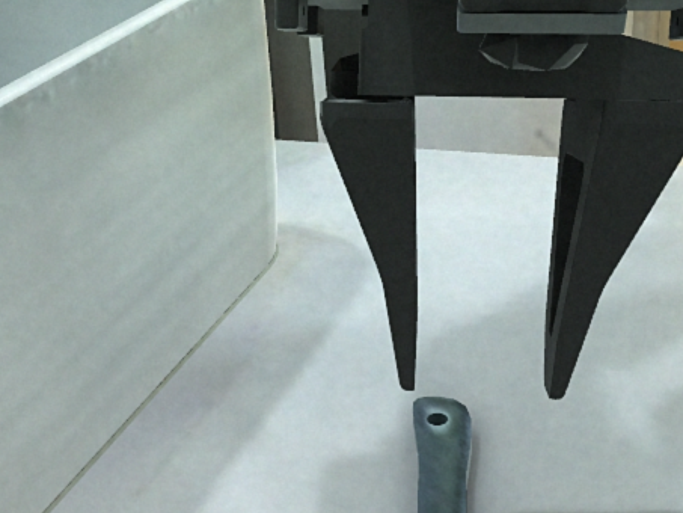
| depth of the surface at (575,196) | 28.4 cm. |
| camera range to the surface at (83,62) | 32.9 cm. |
| the surface at (35,261) camera distance | 31.7 cm. |
| measured distance the surface at (18,192) to the surface at (83,62) | 5.0 cm. |
| more distant of the surface at (20,362) / the surface at (172,38) | The surface at (172,38). |
